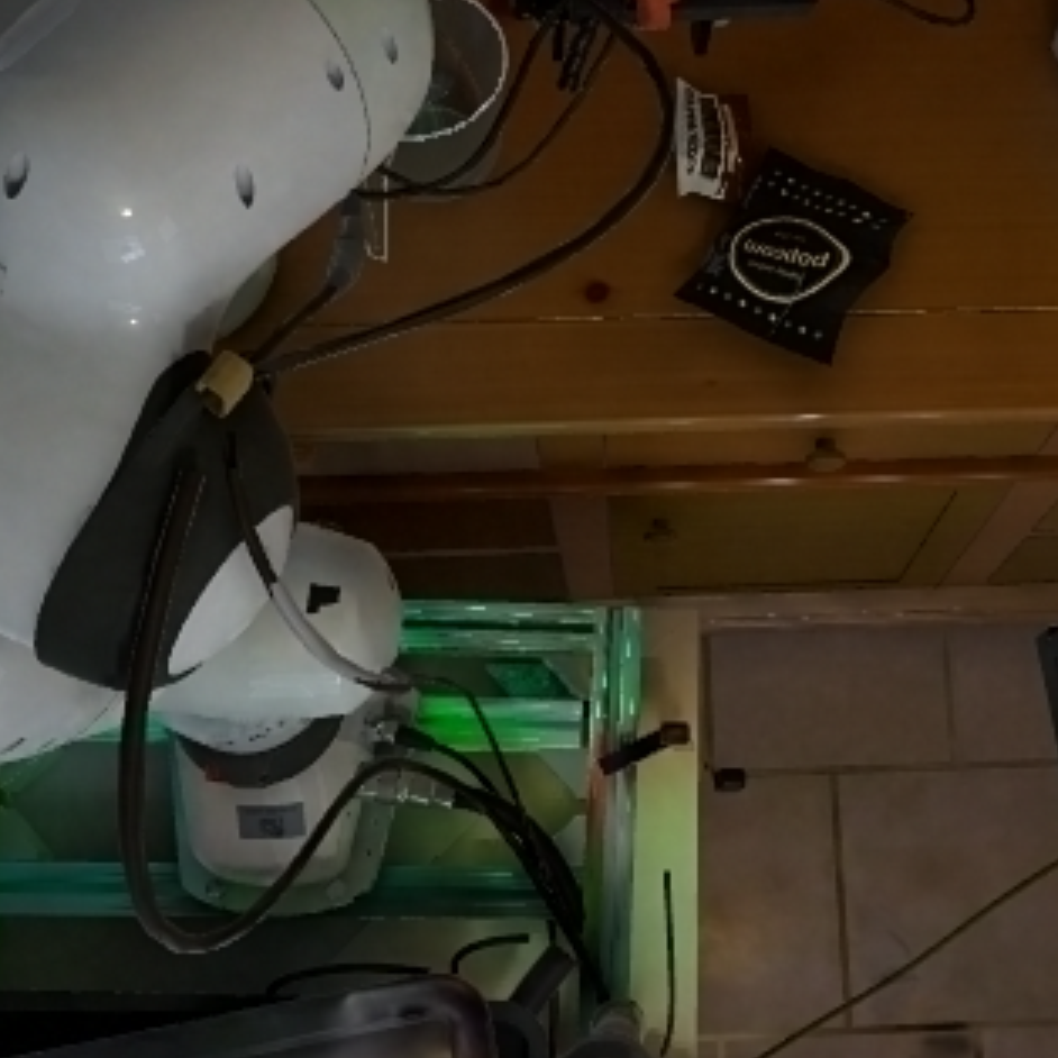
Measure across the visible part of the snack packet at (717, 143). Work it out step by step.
Physical size ~ 8.5 cm
Opposite edges: (714, 198), (721, 94)
Size in pixels = sqrt((721 - 714)**2 + (198 - 94)**2) = 104 px
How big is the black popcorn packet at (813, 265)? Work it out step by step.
Physical size ~ 11.6 cm
Opposite edges: (728, 220), (862, 291)
Size in pixels = sqrt((862 - 728)**2 + (291 - 220)**2) = 152 px
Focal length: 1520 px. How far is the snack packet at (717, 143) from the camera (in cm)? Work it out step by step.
Depth = focal length * physical size / size in pixels = 1520 * 8.5 / 104 = 124.2 cm
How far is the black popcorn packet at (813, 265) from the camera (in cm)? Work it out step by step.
Depth = focal length * physical size / size in pixels = 1520 * 11.6 / 152 = 116.0 cm
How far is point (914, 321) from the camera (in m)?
1.17
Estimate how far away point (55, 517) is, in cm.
46.6
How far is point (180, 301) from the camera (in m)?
0.48
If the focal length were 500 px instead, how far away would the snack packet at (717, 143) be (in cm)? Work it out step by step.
Depth = focal length * physical size / size in pixels = 500 * 8.5 / 104 = 40.9 cm
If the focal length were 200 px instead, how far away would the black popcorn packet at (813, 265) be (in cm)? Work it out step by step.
Depth = focal length * physical size / size in pixels = 200 * 11.6 / 152 = 15.3 cm
